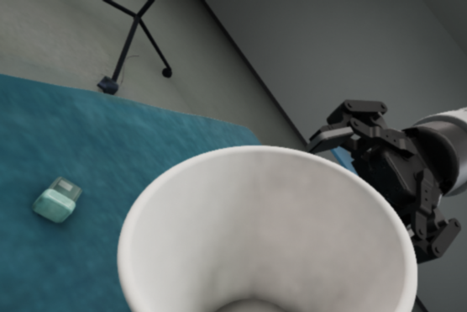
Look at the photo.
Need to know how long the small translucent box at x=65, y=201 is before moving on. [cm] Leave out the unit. 3.6
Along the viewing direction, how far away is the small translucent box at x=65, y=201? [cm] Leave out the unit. 26.7
